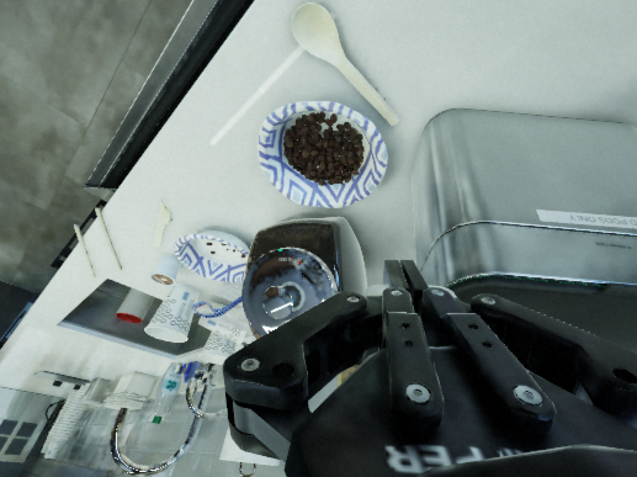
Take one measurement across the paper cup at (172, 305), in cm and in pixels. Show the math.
Physical size: about 13.3 cm
Endpoints: (164, 339), (178, 283)
Size in pixels = sqrt((178 - 164)^2 + (339 - 283)^2) = 58 px
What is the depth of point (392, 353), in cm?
8.4
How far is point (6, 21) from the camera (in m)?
1.084
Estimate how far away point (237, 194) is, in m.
0.469
